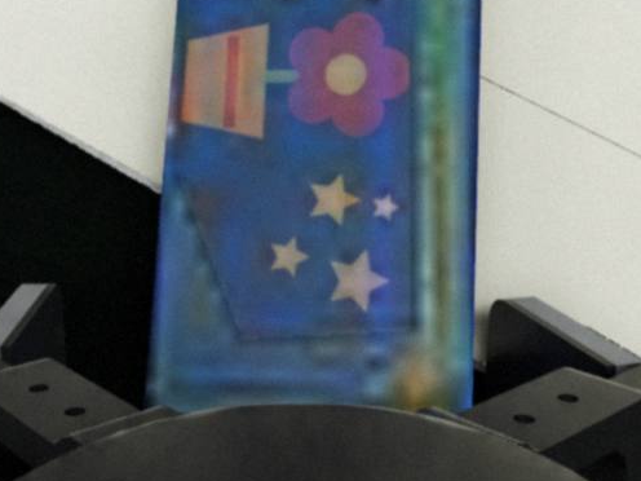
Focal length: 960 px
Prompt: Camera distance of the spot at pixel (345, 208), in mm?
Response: Roughly 163 mm.

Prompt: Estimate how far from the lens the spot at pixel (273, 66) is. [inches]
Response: Roughly 7 in.

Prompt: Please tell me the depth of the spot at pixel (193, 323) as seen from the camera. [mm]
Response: Roughly 159 mm.

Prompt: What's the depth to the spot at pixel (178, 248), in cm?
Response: Roughly 16 cm.

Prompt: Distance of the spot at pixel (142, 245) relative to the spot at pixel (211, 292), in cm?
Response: Roughly 4 cm.

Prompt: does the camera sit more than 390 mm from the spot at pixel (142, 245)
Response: No.

